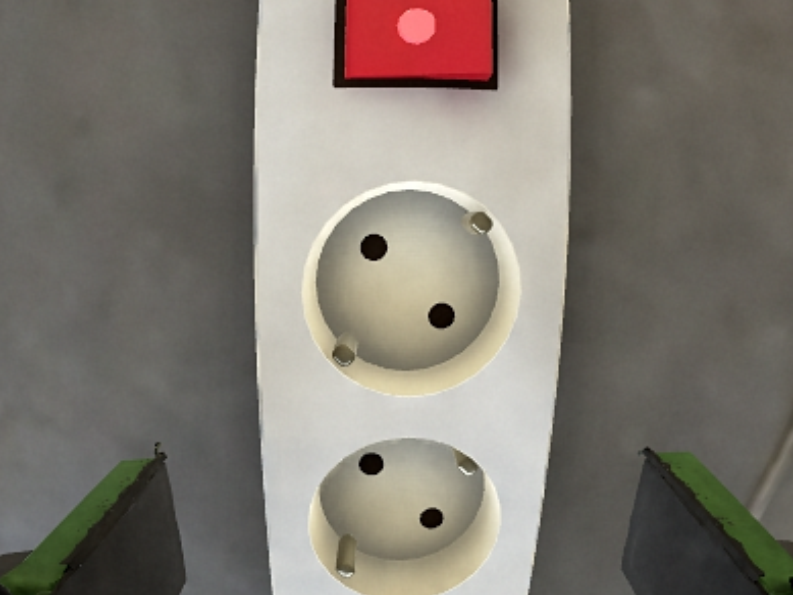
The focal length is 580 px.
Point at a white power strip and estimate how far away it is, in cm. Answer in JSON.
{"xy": [471, 247], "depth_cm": 10.6}
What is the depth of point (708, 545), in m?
0.063
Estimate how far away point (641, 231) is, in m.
0.125
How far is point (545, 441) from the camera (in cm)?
10.1
